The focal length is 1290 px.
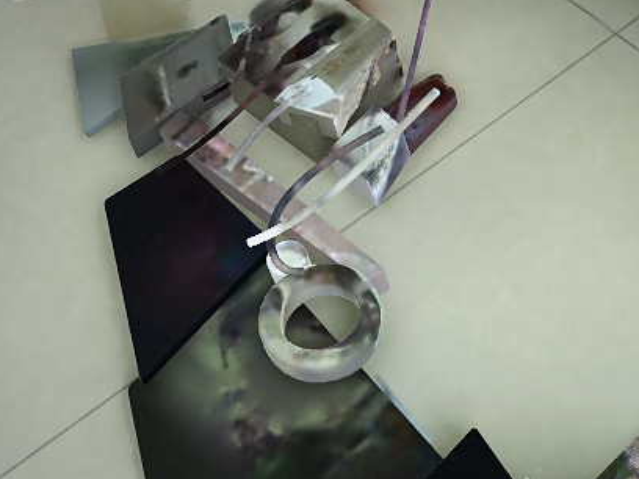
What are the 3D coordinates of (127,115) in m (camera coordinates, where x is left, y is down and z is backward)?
(0.146, -0.095, -0.990)

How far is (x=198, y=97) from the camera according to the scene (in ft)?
3.262

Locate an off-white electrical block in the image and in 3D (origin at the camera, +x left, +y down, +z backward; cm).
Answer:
(292, 85), at (2.0, -11.2, -93.6)

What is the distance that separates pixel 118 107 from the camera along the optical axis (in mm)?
1026

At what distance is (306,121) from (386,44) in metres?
0.086

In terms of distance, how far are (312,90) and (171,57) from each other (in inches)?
5.56

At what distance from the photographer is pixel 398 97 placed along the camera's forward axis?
966 millimetres

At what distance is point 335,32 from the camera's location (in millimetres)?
966

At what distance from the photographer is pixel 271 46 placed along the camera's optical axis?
972 mm

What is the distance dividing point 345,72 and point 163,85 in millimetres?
154

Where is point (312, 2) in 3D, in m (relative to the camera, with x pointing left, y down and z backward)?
(0.005, -0.182, -0.990)

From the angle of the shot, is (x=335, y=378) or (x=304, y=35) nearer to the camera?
(x=335, y=378)

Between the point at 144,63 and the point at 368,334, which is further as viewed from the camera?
the point at 144,63

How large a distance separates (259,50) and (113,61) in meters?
0.148

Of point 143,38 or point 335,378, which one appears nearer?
point 335,378

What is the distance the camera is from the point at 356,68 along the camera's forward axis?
3.059 ft

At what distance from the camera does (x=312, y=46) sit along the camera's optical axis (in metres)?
0.954

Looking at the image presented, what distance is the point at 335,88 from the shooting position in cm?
92.5
